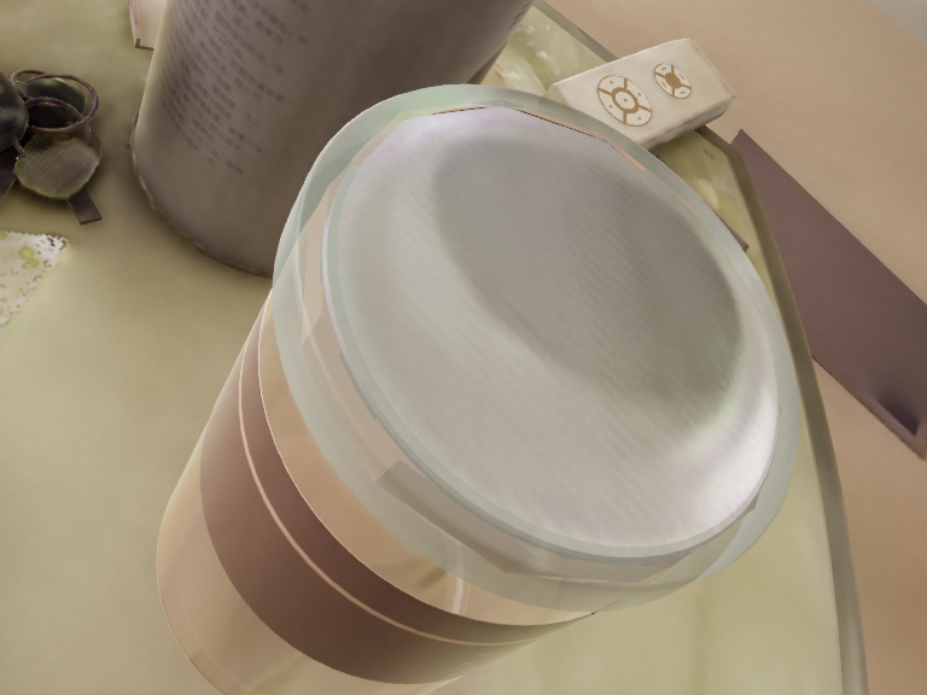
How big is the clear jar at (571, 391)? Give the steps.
Actual size ≈ 10.2 cm
Opposite edges: (326, 145), (738, 558)
Apparent size = √((738 - 326)² + (558 - 145)²) = 583 px
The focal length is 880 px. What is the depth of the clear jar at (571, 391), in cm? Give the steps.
Depth = focal length × actual size / apparent size = 880 × 10.2 / 583 = 15.4 cm
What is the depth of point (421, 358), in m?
0.14
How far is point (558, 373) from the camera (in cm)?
15.4
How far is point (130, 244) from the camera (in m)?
0.30
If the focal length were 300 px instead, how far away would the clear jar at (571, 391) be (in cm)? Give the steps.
Depth = focal length × actual size / apparent size = 300 × 10.2 / 583 = 5.2 cm
